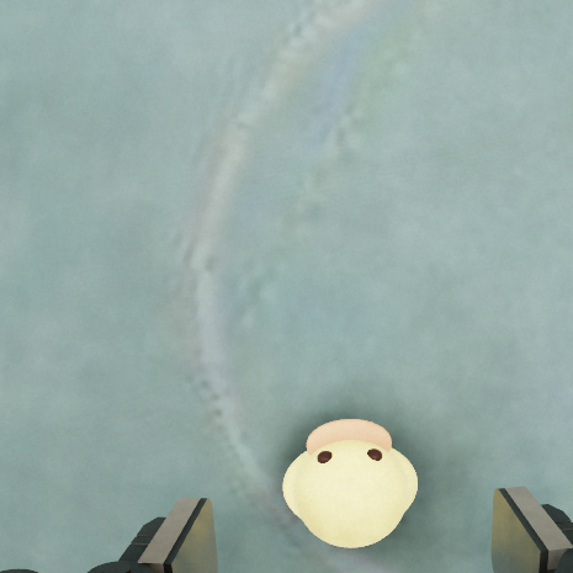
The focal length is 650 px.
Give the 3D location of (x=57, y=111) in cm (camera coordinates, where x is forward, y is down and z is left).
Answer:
(18.9, -5.4, 7.1)

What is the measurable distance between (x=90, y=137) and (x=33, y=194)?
25mm

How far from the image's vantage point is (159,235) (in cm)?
18.8

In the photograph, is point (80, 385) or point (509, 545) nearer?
point (509, 545)

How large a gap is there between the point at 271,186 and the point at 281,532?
0.339 feet

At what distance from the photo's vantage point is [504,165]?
0.179 m

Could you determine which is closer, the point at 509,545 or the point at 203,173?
the point at 509,545

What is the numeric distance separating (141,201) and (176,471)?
0.081 metres

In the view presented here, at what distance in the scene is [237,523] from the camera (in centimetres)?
19.1

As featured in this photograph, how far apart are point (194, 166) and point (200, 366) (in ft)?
0.190

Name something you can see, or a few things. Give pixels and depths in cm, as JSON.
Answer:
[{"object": "small yellow toy", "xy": [355, 505], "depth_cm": 15.2}]

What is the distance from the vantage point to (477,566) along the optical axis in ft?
0.609

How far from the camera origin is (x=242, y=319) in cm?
18.7

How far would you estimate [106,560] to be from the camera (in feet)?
0.639

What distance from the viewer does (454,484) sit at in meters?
0.185

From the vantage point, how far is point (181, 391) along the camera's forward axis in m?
0.190

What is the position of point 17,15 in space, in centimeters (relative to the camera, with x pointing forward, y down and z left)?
(18.8, -8.8, 8.8)
